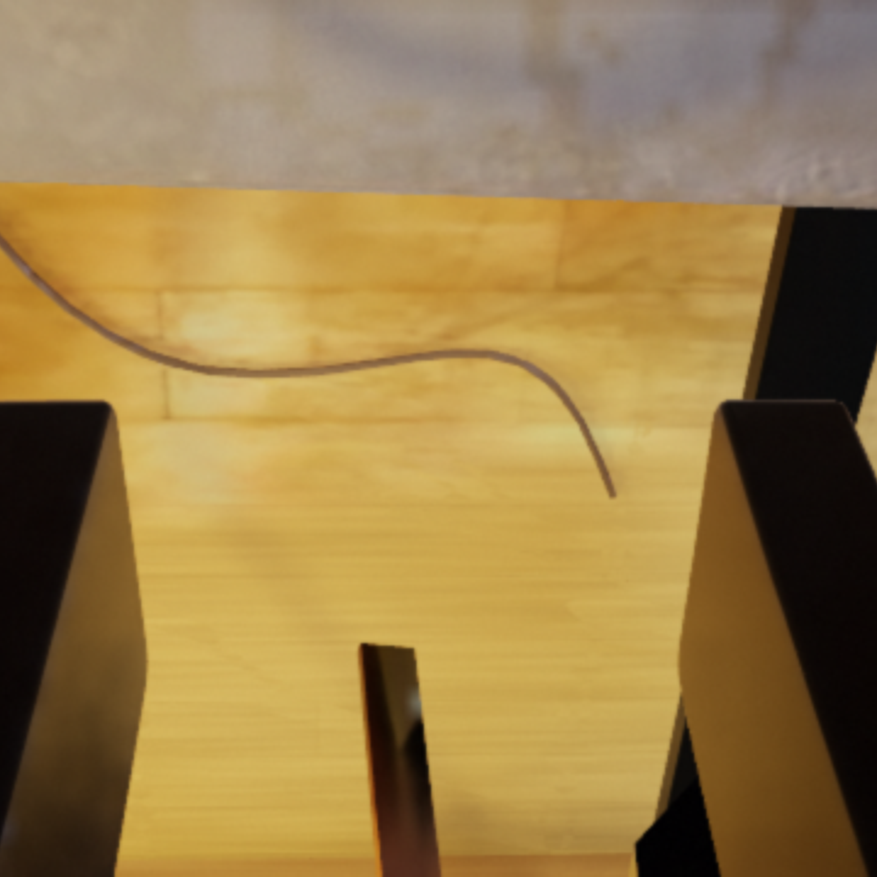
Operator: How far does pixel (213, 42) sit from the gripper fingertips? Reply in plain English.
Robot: It measures 0.119 m.
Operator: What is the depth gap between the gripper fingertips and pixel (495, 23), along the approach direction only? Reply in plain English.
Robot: About 0.118 m.
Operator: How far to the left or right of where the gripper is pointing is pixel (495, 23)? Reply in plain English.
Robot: From here, 0.013 m to the right.
